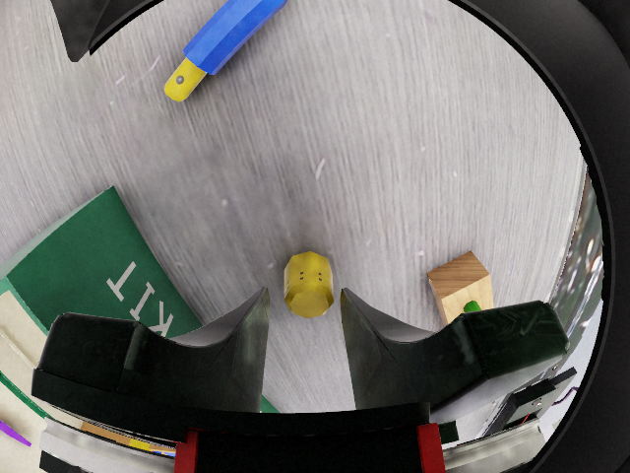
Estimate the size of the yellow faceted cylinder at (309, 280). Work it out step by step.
Real span ≈ 3.5 cm
Edge pixels: (309, 251), (309, 318)
Span in the image = 318 − 251 = 67 px
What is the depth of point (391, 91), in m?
0.116
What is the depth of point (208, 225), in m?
0.146
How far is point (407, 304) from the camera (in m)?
0.181
